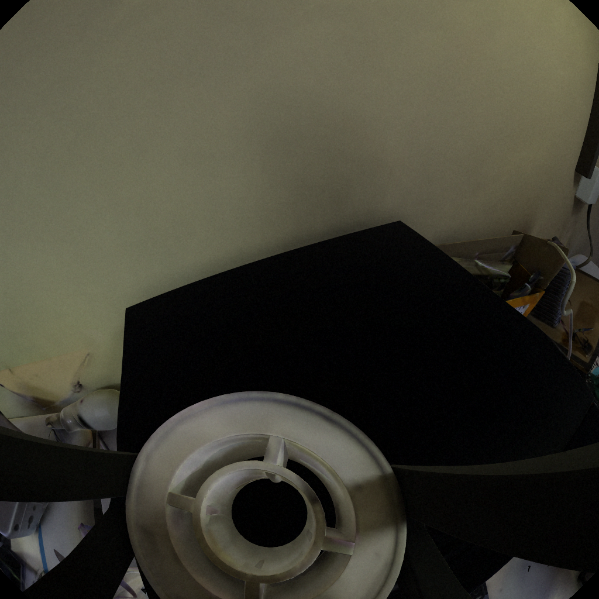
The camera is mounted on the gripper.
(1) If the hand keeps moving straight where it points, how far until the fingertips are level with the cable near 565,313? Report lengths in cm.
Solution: 9.5
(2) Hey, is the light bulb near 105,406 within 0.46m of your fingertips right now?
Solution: yep
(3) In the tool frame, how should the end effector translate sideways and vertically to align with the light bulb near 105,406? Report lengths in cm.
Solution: left 19.9 and down 4.0
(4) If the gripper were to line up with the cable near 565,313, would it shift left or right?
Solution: right
